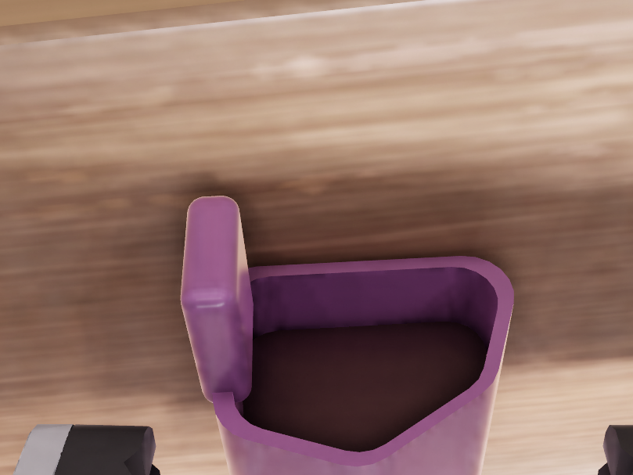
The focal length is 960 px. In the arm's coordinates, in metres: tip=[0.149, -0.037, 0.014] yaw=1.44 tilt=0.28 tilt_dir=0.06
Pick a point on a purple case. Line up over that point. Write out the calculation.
Purple case: pixel (258, 336)
Where the gripper would land: (371, 354)
Offset right in the image ≈ -0.016 m
Offset up in the image ≈ 0.007 m
Image right, in the arm's axes = (cos(yaw), sin(yaw)) = (cos(1.44), sin(1.44)) = (0.130, 0.991)
Image up, in the arm's axes = (-sin(yaw), cos(yaw)) = (-0.991, 0.130)
Move = offset right · image right + offset up · image up = -0.016 · (0.130, 0.991) + 0.007 · (-0.991, 0.130) = (-0.009, -0.015) m
Goal = tip + move = (0.149, -0.037) + (-0.009, -0.015) = (0.140, -0.052) m
Length of the move = √((-0.009)² + (-0.015)²) = 0.017 m
Lined up to begin with (within 0.02 m)? 0.017 < 0.02, so yes
